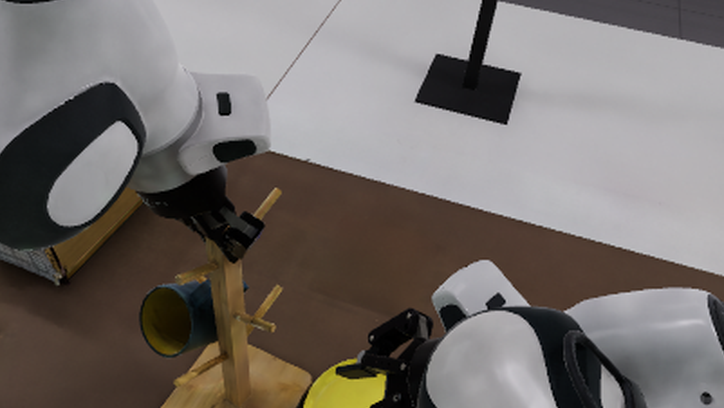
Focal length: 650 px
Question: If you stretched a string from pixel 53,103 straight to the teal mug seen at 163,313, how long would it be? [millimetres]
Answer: 475

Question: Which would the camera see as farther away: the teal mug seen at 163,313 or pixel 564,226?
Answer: pixel 564,226

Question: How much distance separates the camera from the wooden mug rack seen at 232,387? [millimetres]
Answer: 830

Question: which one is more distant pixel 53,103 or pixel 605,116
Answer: pixel 605,116

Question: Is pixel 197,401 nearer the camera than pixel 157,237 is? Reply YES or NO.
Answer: YES

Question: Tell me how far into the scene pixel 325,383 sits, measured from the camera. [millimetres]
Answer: 870

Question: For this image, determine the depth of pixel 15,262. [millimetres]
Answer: 995

